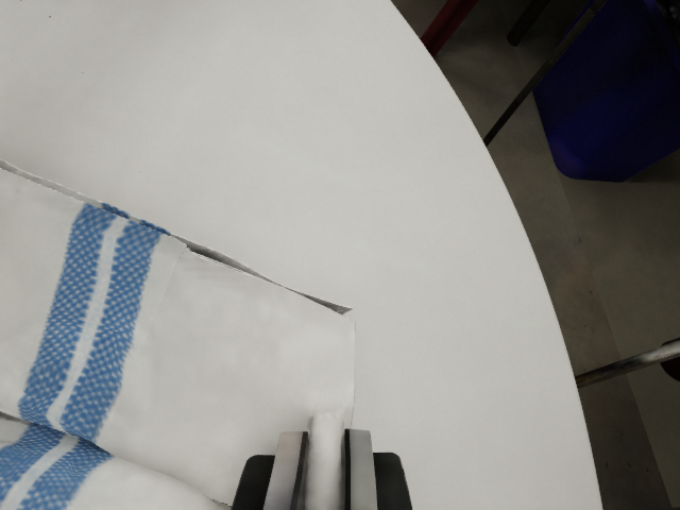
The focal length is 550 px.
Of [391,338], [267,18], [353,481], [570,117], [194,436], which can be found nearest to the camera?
[353,481]

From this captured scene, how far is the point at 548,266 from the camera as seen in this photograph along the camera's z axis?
119.7cm

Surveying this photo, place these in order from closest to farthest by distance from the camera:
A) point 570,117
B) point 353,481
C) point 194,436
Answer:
point 353,481 → point 194,436 → point 570,117

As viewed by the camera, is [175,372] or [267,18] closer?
[175,372]

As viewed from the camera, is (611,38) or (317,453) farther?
(611,38)

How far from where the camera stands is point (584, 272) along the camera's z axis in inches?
48.02

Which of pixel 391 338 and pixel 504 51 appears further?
pixel 504 51

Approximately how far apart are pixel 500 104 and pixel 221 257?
1.321m

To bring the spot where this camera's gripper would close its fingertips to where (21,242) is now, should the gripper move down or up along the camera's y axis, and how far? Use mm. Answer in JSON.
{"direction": "up", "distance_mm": 56}

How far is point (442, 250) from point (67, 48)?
19.2 centimetres

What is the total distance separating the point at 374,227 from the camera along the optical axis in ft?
0.835

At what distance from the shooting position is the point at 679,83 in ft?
3.332

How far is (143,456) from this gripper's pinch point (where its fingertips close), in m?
0.053

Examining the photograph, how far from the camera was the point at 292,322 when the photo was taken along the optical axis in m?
0.158

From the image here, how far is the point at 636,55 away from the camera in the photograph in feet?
3.559

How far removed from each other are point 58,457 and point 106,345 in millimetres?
31

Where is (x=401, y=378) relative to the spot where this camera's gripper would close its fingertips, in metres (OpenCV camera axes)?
(0.029, -0.001, 0.087)

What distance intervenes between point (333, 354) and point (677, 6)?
1.413 m

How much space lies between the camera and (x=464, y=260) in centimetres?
26.2

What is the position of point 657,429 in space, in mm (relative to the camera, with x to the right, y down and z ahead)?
(636, 350, 1105)

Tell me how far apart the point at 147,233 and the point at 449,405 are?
0.140 m

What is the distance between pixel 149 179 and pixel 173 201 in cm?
1.4

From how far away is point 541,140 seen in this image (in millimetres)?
1354

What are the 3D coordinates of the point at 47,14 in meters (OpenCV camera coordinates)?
(-0.132, -0.109, 0.249)

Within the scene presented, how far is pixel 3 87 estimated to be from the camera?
22.8 centimetres

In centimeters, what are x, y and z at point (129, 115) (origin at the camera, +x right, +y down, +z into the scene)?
(-9.2, -6.1, 24.0)

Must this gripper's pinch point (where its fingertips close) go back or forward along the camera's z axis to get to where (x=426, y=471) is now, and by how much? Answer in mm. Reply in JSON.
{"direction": "forward", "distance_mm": 74}
